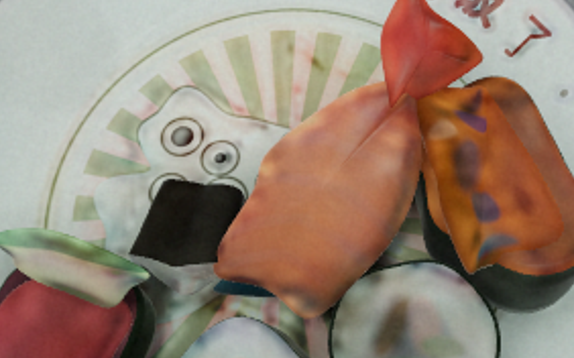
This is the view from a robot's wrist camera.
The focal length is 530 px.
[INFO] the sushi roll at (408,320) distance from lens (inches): 4
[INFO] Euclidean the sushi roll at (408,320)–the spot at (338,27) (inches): 4
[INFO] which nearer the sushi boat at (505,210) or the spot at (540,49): sushi boat at (505,210)
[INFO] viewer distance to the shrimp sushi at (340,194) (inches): 4
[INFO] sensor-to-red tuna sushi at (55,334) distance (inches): 5
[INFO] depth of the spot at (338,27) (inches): 6
